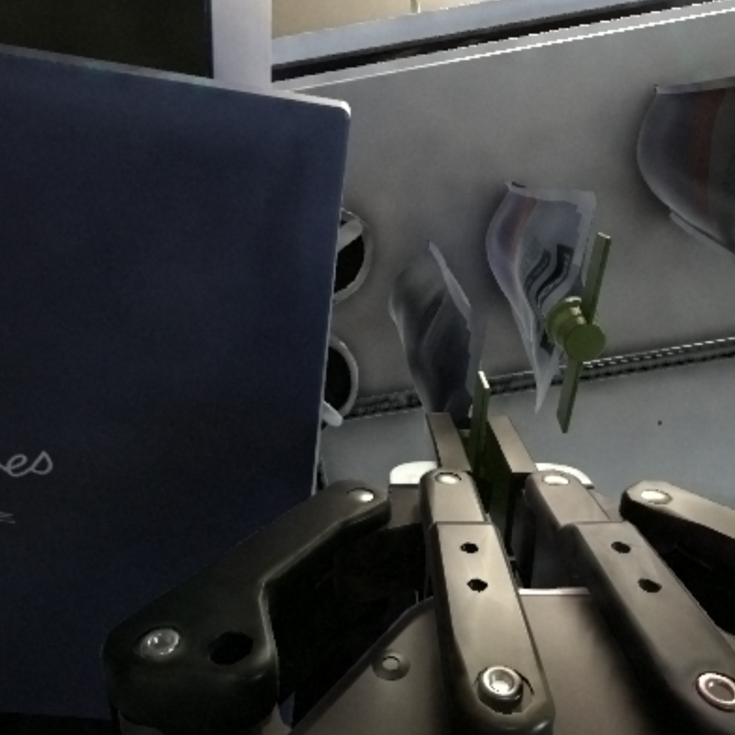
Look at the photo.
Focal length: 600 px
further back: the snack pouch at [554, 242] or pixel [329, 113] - the snack pouch at [554, 242]
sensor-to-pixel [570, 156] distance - 27.9 centimeters
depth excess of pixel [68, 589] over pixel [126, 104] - 9.4 centimeters
